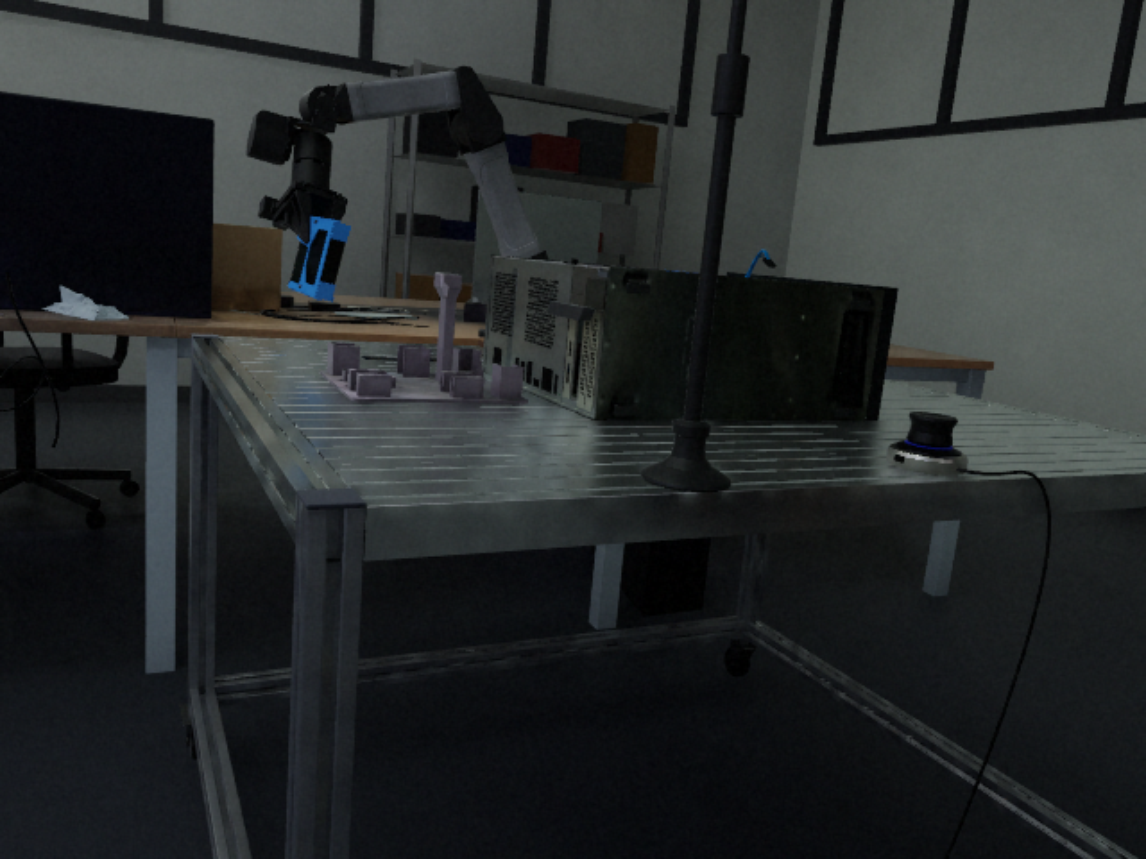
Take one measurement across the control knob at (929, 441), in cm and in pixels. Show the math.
Physical span ≈ 6.1 cm
Opposite edges: (925, 473), (933, 413)
Span in the image = √((933 - 925)² + (473 - 413)²) = 61 px
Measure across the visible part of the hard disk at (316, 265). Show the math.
Physical span ≈ 11.1 cm
Opposite edges: (309, 296), (327, 218)
Span in the image = √((327 - 309)² + (296 - 218)²) = 80 px
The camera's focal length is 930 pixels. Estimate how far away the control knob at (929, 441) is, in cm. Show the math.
Distance = focal length · physical span / span in the image = 930 · 6.1 / 61 = 93.0 cm
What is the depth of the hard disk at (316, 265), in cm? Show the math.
Distance = focal length · physical span / span in the image = 930 · 11.1 / 80 = 129.0 cm
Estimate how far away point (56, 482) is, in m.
2.82
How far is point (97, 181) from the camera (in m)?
1.78
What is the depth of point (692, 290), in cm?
105.8
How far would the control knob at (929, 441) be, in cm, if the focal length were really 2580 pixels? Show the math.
Distance = focal length · physical span / span in the image = 2580 · 6.1 / 61 = 258.0 cm
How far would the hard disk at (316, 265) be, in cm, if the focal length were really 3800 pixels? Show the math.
Distance = focal length · physical span / span in the image = 3800 · 11.1 / 80 = 527.2 cm
